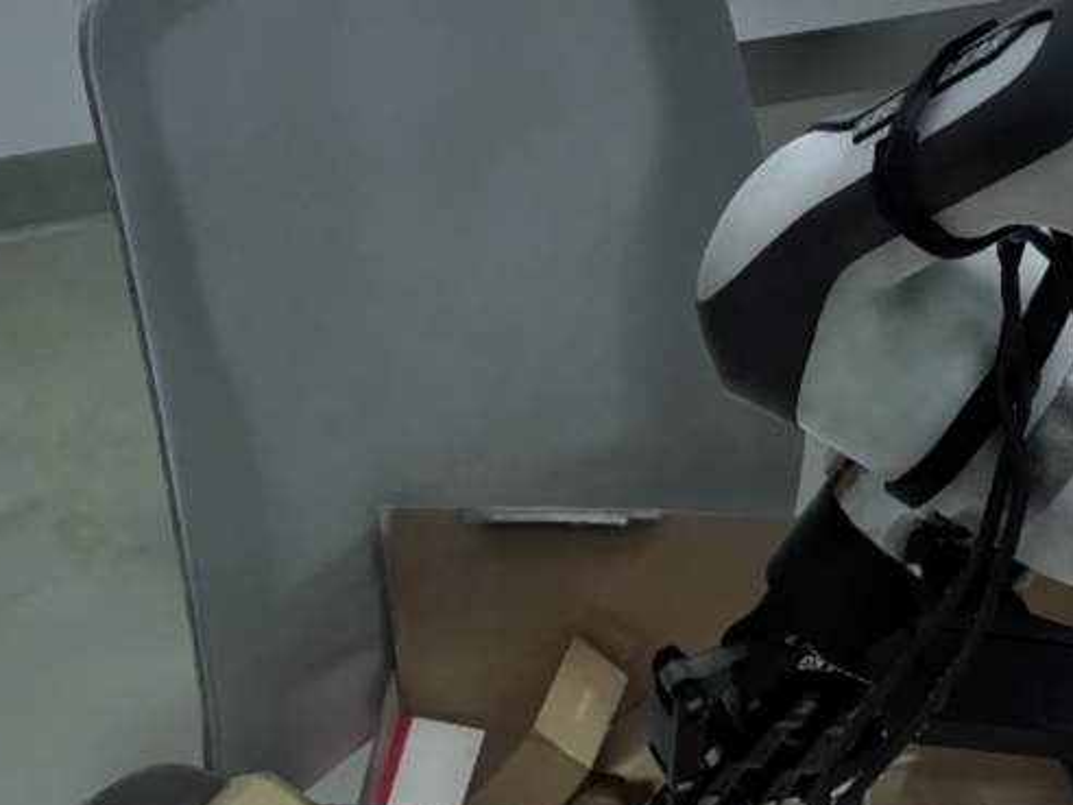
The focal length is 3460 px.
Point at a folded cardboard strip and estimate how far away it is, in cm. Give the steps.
Location: (598, 690)
Edge pixels: (532, 730), (590, 768)
Span in pixels = √((590 − 532)² + (768 − 730)²) = 69 px
Real span ≈ 4.0 cm
Depth = focal length × real span ÷ span in pixels = 3460 × 4.0 ÷ 69 = 200.6 cm
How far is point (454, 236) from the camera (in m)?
2.05
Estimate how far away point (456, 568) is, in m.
2.06
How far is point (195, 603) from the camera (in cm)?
193.3
